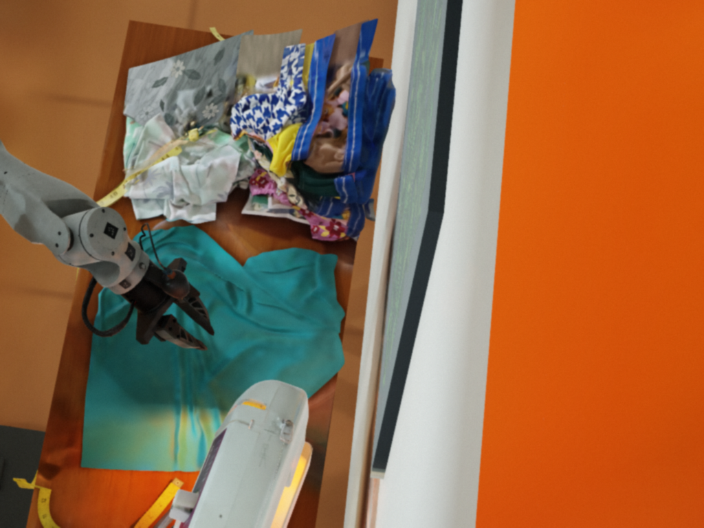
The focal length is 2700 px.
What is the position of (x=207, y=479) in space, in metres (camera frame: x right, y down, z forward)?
(-0.202, 0.301, 3.769)

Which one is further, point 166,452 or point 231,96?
point 231,96

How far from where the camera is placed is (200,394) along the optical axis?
4161 millimetres

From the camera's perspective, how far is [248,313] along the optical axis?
423.8 cm

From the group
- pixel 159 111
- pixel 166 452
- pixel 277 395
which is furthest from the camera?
pixel 159 111

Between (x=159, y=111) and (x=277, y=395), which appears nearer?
(x=277, y=395)

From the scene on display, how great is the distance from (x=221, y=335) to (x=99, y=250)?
398 millimetres

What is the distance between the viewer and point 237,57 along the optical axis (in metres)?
4.448

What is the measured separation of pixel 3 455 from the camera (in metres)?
4.895

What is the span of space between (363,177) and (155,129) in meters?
0.357

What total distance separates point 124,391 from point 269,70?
0.595 m

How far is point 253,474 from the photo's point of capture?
3768 millimetres

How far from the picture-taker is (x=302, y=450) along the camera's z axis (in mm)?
4028

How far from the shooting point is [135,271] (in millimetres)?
3935

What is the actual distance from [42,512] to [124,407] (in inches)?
8.48

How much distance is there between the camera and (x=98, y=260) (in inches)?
153.55

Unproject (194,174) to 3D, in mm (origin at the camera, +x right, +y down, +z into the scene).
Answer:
(-252, -142, 4316)
